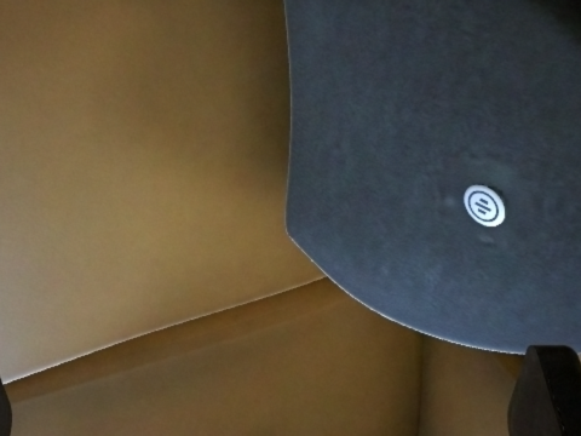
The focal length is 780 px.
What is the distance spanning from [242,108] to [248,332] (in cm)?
21.0

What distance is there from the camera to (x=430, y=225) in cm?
38.0

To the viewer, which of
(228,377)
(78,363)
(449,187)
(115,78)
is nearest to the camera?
(449,187)

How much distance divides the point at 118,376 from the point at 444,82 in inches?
14.25

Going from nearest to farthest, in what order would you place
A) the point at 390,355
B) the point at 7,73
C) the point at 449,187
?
the point at 449,187
the point at 7,73
the point at 390,355

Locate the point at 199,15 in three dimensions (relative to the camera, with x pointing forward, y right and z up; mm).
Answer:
(419, -49, 109)

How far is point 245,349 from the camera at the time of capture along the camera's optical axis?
2.023ft

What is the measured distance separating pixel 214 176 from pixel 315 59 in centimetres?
13.7

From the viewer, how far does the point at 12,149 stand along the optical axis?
411 millimetres

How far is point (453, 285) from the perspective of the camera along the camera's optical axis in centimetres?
39.2

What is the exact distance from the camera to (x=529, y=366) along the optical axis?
124mm

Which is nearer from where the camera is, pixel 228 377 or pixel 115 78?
pixel 115 78

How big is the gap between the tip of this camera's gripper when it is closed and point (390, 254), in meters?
0.280

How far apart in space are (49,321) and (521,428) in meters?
0.431

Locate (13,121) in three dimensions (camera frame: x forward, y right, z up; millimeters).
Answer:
(402, -143, 50)

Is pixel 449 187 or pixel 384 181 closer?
pixel 449 187

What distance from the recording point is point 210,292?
0.567 m

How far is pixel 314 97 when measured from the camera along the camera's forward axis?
0.395 meters

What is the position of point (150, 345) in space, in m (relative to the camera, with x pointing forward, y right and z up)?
(0.588, -0.105, -0.096)

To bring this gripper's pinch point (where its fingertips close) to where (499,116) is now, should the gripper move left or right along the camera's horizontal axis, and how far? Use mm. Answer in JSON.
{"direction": "right", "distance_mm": 90}

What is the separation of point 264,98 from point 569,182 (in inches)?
8.41

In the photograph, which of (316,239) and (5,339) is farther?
(5,339)

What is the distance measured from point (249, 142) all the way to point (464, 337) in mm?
179

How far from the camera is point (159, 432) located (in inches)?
24.38

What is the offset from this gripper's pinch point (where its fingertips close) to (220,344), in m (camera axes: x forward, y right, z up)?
(0.466, -0.048, -0.081)

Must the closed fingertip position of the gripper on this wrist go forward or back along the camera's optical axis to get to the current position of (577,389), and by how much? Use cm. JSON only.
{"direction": "back", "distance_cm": 2.3}

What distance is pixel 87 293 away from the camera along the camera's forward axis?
1.670 ft
